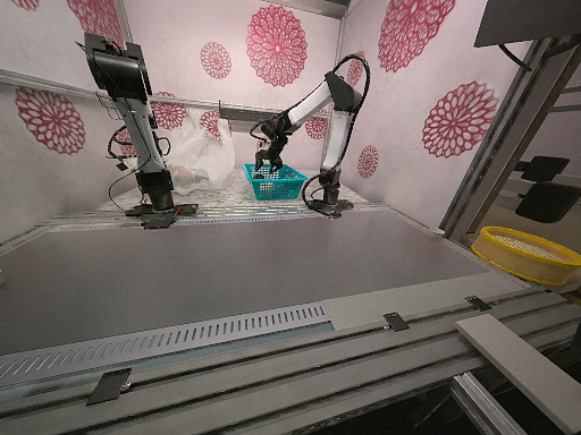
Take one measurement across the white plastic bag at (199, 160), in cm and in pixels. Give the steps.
True size ≈ 36.0 cm
Edge pixels: (192, 110), (203, 189)
Size in the image = sqrt((203 - 192)^2 + (189 - 110)^2) = 80 px
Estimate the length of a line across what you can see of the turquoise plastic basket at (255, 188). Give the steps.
True size ≈ 23.0 cm
Edge pixels: (248, 181), (302, 183)
Size in the image = sqrt((302 - 248)^2 + (183 - 181)^2) = 54 px
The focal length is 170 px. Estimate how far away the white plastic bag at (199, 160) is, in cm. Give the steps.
Depth = focal length * true size / size in the image = 170 * 36.0 / 80 = 76.5 cm
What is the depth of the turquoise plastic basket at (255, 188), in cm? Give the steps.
Depth = focal length * true size / size in the image = 170 * 23.0 / 54 = 72.4 cm
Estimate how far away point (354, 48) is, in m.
1.026
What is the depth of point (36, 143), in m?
0.512
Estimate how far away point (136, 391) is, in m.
0.206
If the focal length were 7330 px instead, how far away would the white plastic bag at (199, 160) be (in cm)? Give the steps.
Depth = focal length * true size / size in the image = 7330 * 36.0 / 80 = 3298.5 cm
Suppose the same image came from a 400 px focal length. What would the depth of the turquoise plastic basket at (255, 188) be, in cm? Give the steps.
Depth = focal length * true size / size in the image = 400 * 23.0 / 54 = 170.4 cm
